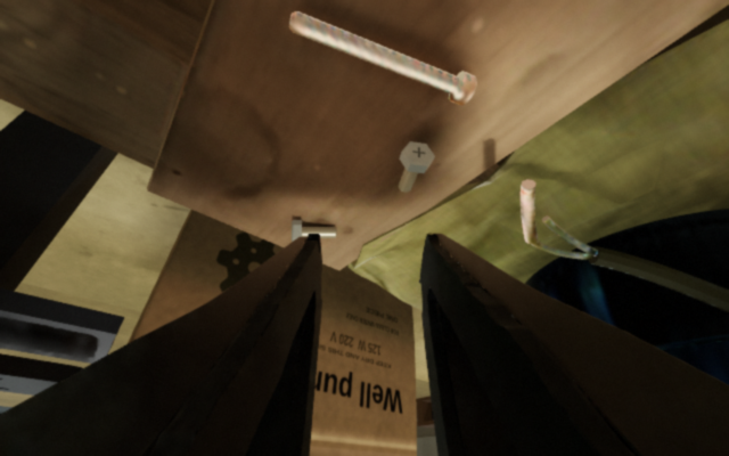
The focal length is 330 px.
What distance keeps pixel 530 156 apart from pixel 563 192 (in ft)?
0.073

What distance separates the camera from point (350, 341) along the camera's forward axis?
0.457 m

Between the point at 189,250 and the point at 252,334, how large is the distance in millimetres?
397

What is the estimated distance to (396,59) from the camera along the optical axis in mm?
82

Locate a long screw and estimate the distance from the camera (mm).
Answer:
[391,60], 82 mm

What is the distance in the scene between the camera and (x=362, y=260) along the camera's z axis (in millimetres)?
167

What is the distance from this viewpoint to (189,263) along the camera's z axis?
0.375m

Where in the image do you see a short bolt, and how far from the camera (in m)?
(415,154), 0.104 m

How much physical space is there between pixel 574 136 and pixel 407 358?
1.477 feet

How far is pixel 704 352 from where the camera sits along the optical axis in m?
0.100

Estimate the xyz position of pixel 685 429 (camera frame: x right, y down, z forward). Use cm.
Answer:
(2.3, 1.5, 2.4)

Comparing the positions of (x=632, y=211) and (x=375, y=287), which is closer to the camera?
(x=632, y=211)

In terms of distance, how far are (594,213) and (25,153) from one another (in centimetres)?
38.2

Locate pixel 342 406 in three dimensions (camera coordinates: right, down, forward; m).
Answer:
(-0.028, 0.223, 0.409)

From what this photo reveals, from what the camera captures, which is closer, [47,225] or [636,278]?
[636,278]

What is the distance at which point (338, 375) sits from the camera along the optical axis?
16.71 inches

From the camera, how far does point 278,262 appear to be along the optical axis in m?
0.060

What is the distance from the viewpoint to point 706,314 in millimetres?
101
